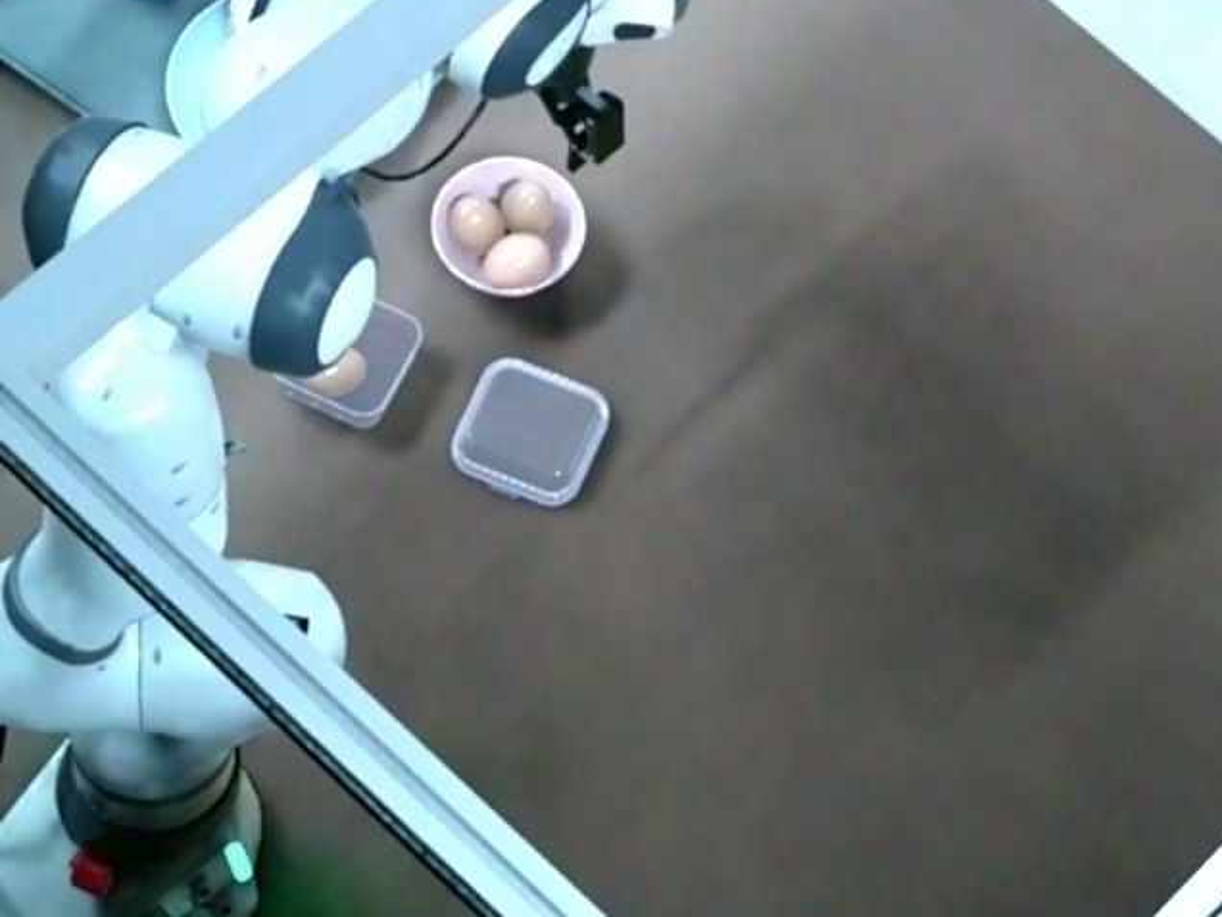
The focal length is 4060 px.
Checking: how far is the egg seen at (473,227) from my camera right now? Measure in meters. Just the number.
3.14
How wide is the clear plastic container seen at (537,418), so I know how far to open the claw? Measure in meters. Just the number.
0.10
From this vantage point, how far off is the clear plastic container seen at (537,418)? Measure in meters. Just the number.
3.08
